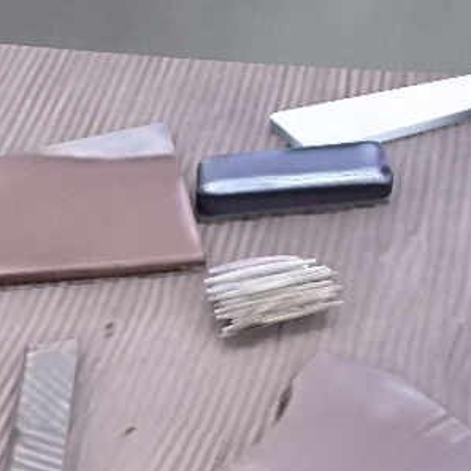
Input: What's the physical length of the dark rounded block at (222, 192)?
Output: About 0.15 metres
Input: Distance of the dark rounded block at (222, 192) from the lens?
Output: About 1.21 metres
